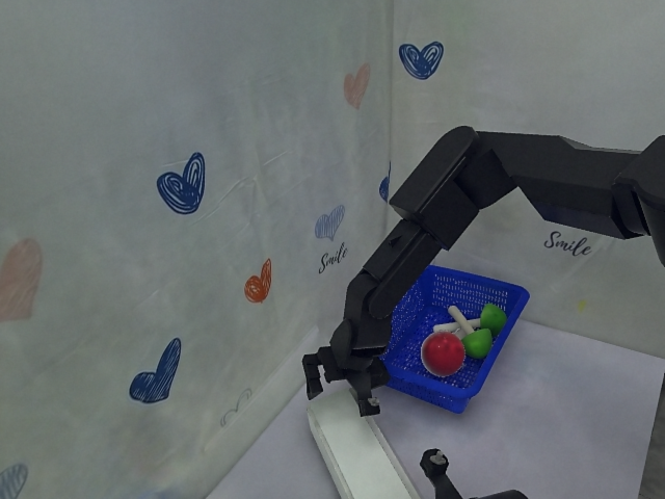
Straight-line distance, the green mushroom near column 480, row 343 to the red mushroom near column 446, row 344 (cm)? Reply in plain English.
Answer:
~8 cm
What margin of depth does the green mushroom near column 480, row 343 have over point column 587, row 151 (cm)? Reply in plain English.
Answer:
The green mushroom near column 480, row 343 is farther by 43 cm.
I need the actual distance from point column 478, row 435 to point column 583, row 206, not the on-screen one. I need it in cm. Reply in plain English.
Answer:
About 51 cm, straight-line.
